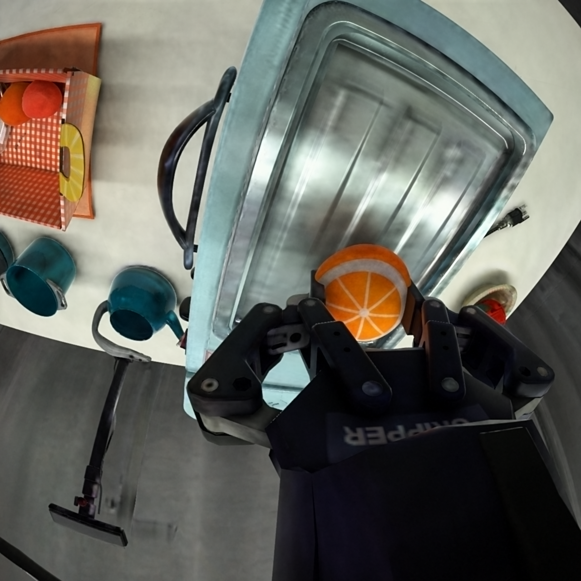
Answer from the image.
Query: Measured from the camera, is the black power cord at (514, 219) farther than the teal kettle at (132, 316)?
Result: no
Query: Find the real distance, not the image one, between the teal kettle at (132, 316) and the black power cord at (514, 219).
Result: Approximately 698 millimetres.
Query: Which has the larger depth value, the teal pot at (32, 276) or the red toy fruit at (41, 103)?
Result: It's the teal pot.
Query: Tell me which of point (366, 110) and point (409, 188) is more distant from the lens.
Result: I think point (409, 188).
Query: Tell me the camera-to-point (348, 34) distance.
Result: 90 millimetres.
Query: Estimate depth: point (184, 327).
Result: 518 millimetres from the camera.
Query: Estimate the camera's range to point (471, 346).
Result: About 125 millimetres from the camera.
